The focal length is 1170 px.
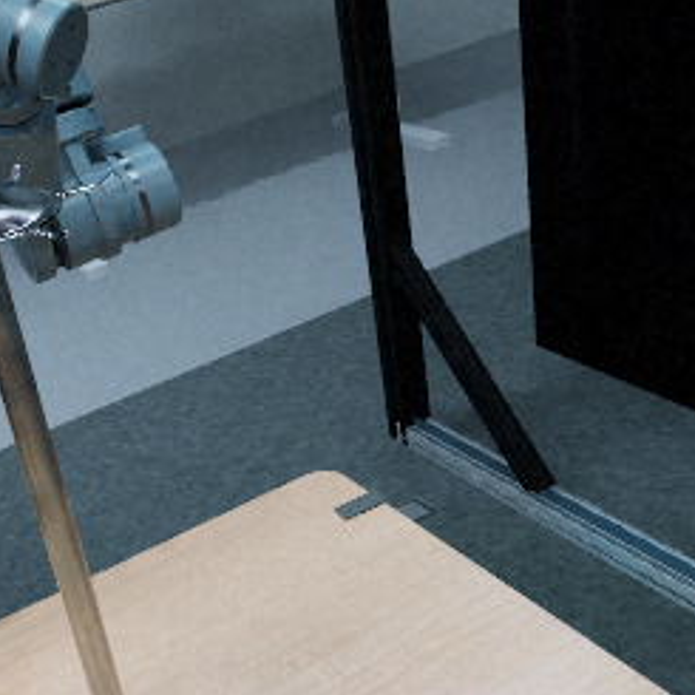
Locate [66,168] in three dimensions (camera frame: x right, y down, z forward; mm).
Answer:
(-231, -146, 955)

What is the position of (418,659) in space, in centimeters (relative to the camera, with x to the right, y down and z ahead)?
(4.8, 21.2, 78.6)

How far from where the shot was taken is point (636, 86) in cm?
205.6

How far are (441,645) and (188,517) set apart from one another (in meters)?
1.338

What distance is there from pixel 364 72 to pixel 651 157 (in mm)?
528

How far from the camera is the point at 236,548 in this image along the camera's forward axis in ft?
3.036

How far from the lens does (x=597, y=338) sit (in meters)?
2.342

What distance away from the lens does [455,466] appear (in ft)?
6.866

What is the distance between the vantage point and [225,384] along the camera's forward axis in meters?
2.543

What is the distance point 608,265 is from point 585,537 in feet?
1.952

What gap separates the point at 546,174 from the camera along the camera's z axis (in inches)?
91.00

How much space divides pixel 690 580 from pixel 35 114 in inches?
48.91

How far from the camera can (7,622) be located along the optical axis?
872 mm

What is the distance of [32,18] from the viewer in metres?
0.718

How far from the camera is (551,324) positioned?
2.445m

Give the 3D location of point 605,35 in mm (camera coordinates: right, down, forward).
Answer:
(414, -505, 2050)
